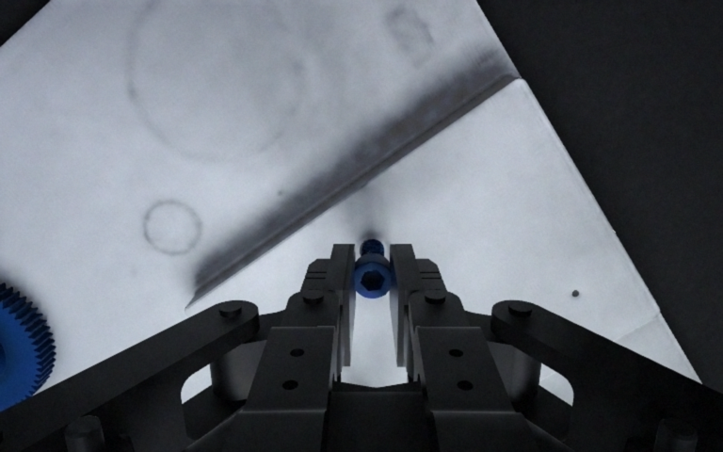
### How far is the spot at pixel 667,94 away from the spot at pixel 641,159 in millimetres? Use a full sentence.
In the real scene, the spot at pixel 667,94 and the spot at pixel 641,159 are separated by 25mm, point to point.

### Can you tell me which is farther away, the small blue fastener at 375,282 or the spot at pixel 641,159? Use a full sentence.
Of the small blue fastener at 375,282 and the spot at pixel 641,159, the more distant from the viewpoint is the spot at pixel 641,159.

### I'd like the distance from the camera to the spot at pixel 664,298. (Unit: millimetres) Use a full sentence.
Relative to the camera, the spot at pixel 664,298 sits at a depth of 205mm.

### I want to know how far the spot at pixel 8,141 is from the camera. (Unit: millimetres) Use a full sentence.
Seen from the camera, the spot at pixel 8,141 lies at a depth of 184mm.

